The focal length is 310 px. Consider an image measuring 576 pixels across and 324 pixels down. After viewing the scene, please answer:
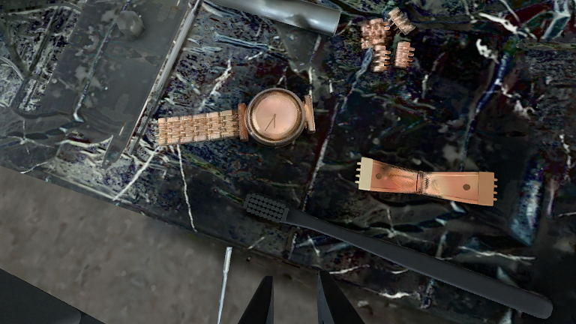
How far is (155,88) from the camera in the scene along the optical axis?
0.731 feet

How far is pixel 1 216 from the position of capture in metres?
0.222

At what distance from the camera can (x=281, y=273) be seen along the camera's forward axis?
0.656ft

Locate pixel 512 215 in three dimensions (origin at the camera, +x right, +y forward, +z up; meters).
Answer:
(0.141, 0.193, -0.034)

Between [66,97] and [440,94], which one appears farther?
[66,97]

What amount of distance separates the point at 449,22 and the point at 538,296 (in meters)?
0.184

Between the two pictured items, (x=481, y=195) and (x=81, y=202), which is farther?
(x=81, y=202)

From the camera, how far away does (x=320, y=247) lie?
0.199m

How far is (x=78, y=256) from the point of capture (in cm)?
21.3

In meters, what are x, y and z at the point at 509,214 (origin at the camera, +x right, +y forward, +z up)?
(0.140, 0.193, -0.033)

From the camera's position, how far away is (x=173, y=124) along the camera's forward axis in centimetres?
21.8

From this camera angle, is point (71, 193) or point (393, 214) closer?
point (393, 214)

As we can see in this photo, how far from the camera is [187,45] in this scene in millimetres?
232

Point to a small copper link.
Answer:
(398, 63)

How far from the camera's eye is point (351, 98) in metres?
0.214

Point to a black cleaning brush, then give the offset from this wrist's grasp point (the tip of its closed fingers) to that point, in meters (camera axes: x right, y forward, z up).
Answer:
[442,272], offset (0.090, 0.077, -0.023)

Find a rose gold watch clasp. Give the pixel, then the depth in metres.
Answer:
[388, 174], 0.199 metres

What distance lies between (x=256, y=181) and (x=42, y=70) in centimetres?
19.1

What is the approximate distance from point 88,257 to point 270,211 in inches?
5.24

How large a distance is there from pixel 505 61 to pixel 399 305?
17.7cm
